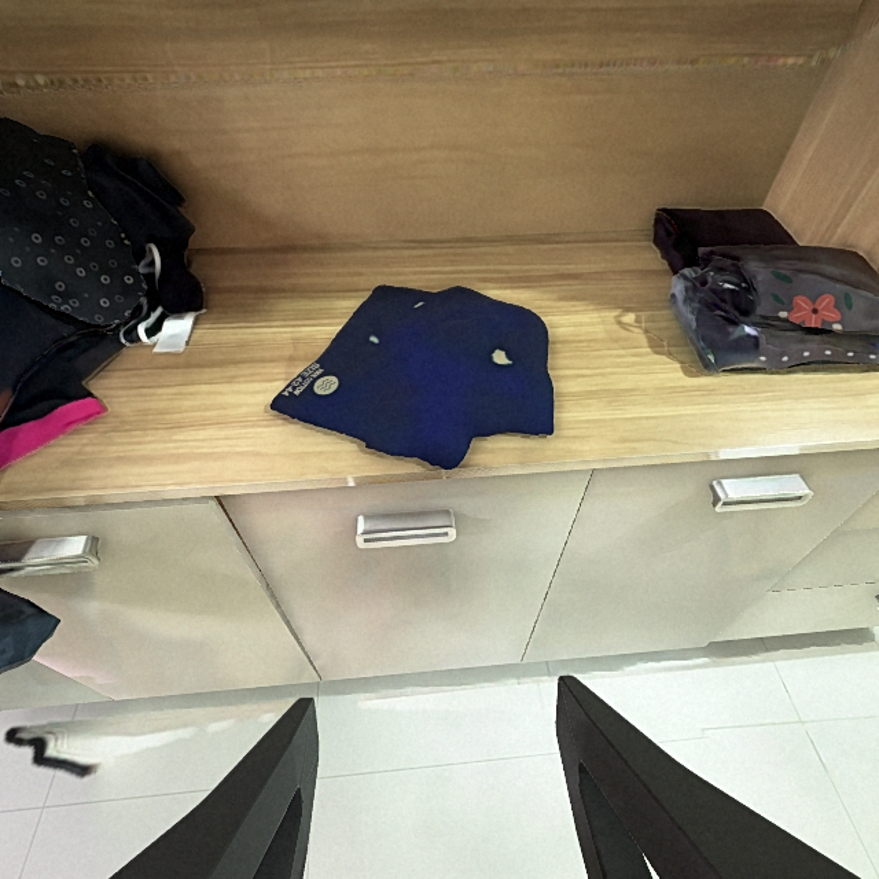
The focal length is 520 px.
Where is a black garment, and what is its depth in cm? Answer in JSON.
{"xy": [51, 393], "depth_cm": 55.5}
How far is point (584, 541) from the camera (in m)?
0.675
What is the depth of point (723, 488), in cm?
58.2
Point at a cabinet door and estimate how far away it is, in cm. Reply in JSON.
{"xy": [195, 584], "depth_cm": 63.9}
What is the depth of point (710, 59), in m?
0.659
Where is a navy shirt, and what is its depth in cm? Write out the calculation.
Pixel: (434, 359)
Edge pixels: (331, 342), (553, 408)
Span in the image = √((553 − 331)² + (408 − 342)²) = 232 px
Real span ≈ 26.9 cm
Depth = focal length × real span / span in the image = 520 × 26.9 / 232 = 60.3 cm
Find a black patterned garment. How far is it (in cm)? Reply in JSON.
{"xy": [43, 188], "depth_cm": 56.5}
